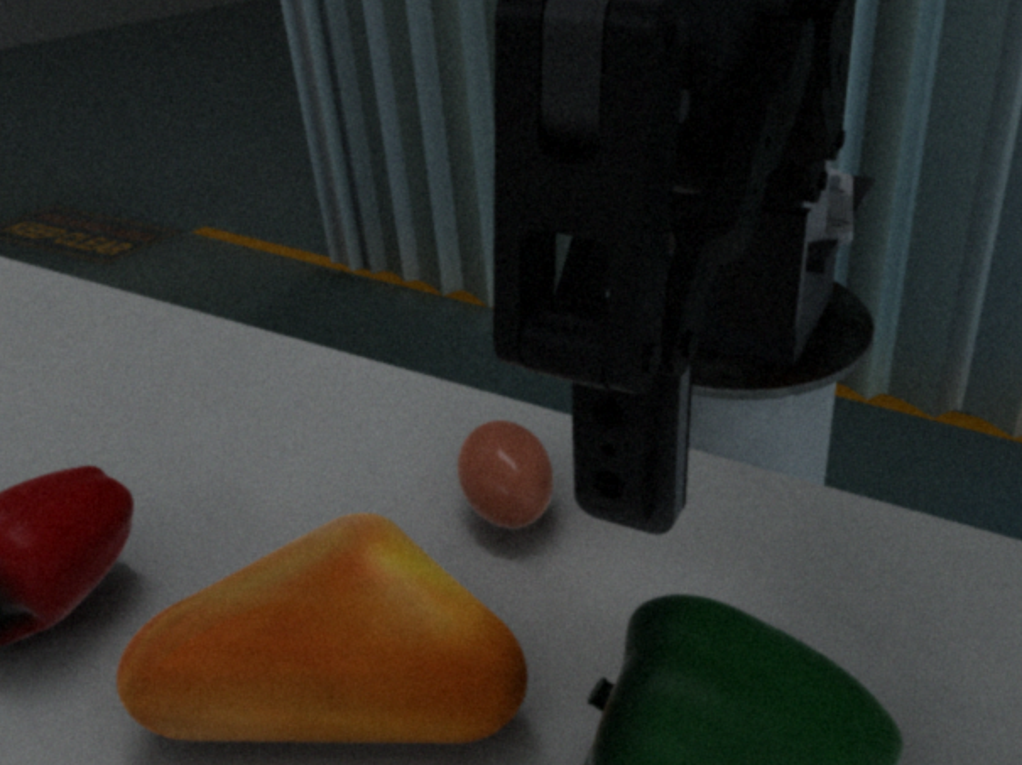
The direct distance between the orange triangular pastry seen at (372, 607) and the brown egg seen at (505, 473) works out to ten centimetres.
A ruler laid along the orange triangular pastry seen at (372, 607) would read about twelve centimetres.
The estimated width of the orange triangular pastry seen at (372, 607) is eight centimetres.
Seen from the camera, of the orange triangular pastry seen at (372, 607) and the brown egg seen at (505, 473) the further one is the brown egg.
